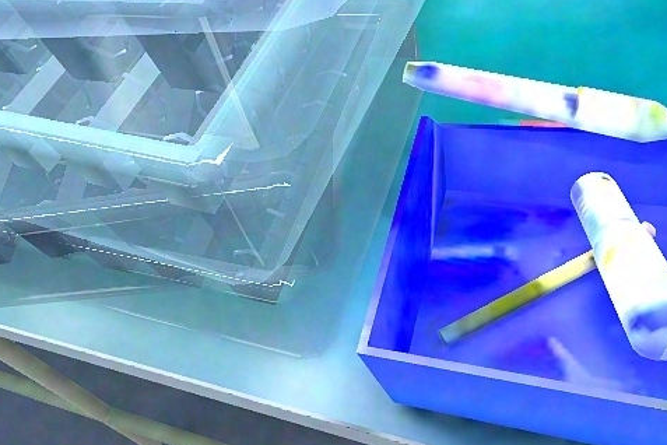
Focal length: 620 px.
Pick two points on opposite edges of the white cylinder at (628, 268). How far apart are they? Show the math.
True size ~ 2.2 cm
Opposite edges: (604, 283), (659, 250)
Size in pixels = sqrt((659 - 604)**2 + (283 - 250)**2) = 64 px
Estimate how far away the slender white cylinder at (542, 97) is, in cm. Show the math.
True size ~ 1.4 cm
Opposite edges: (539, 117), (546, 82)
Size in pixels = sqrt((546 - 539)**2 + (117 - 82)**2) = 36 px
Distance from the camera = focal length * true size / size in pixels = 620 * 1.4 / 36 = 24.1 cm
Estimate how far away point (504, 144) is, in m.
0.288
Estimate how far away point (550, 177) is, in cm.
28.6
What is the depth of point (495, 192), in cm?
29.9
